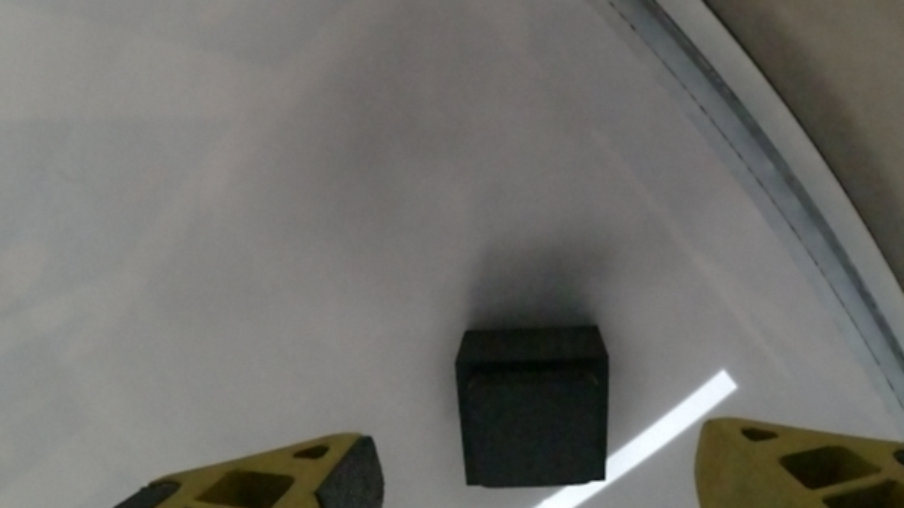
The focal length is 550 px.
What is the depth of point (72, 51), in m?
0.122
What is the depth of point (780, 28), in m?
0.157
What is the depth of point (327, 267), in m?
0.129
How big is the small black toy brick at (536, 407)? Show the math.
True span ≈ 3.2 cm
Edges: (458, 411), (608, 404)
Apparent span = √((608 − 458)² + (411 − 404)²) = 150 px
